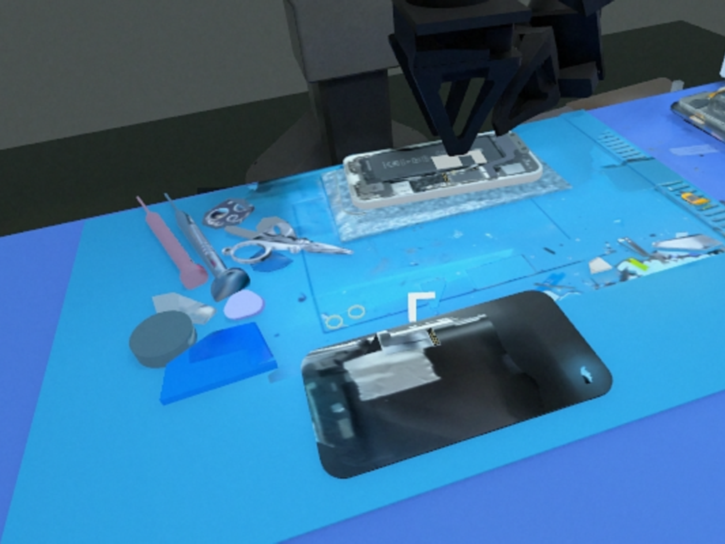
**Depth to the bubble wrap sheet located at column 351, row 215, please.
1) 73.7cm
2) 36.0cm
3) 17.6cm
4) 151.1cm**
2

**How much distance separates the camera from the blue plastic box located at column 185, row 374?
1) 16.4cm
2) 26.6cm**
2

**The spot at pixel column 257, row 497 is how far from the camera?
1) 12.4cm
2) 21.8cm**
2

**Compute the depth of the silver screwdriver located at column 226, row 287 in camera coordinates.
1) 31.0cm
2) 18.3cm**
1

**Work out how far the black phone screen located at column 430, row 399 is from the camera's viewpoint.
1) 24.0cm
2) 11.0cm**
1

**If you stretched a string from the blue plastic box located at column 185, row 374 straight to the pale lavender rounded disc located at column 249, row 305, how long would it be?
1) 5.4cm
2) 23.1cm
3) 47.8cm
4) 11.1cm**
1

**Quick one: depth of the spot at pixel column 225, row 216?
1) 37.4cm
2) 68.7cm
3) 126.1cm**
1

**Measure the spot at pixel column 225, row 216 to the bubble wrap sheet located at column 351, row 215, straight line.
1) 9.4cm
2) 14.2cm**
1

